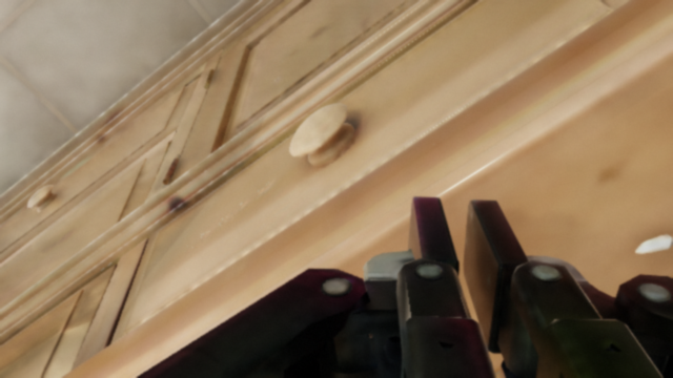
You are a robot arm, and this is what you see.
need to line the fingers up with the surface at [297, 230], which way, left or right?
left
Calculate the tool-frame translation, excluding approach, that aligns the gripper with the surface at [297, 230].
left: 1.8in / down: 1.5in
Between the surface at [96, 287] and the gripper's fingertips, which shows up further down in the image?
the surface at [96, 287]
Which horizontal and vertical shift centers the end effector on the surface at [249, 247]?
left: 3.3in / down: 4.2in
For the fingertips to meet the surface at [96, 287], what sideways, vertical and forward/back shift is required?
left: 8.9in / down: 7.9in / forward: 12.1in
